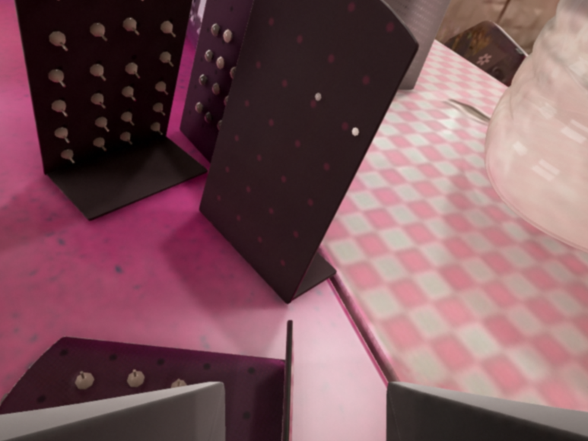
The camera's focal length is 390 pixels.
Query: Please estimate how far the spot at pixel 14,303 lies from the black stud card seen at 119,125. Use a full sentence.
Result: The actual distance between the spot at pixel 14,303 and the black stud card seen at 119,125 is close to 87 mm.
Query: Please estimate how far the spot at pixel 418,221 lies from the spot at pixel 243,150. Use a full sentence.
Result: The actual distance between the spot at pixel 418,221 and the spot at pixel 243,150 is close to 105 mm.
Query: Please estimate how far the spot at pixel 437,374 lies from the spot at pixel 31,134. Use a full sentence.
Result: The actual distance between the spot at pixel 437,374 and the spot at pixel 31,134 is close to 215 mm.
Query: Please estimate how far the spot at pixel 557,265 lies from the spot at pixel 265,48. Use a full sentence.
Result: The actual distance between the spot at pixel 557,265 and the spot at pixel 265,48 is close to 182 mm.
Query: How far off is the black stud card seen at 119,125 from whoever took this picture? Use a full sentence.
Result: The estimated depth of the black stud card seen at 119,125 from the camera is 183 mm.
Query: How far does the camera sit from the spot at pixel 557,265? Use a full sentence.
Result: The camera sees the spot at pixel 557,265 at a depth of 200 mm.
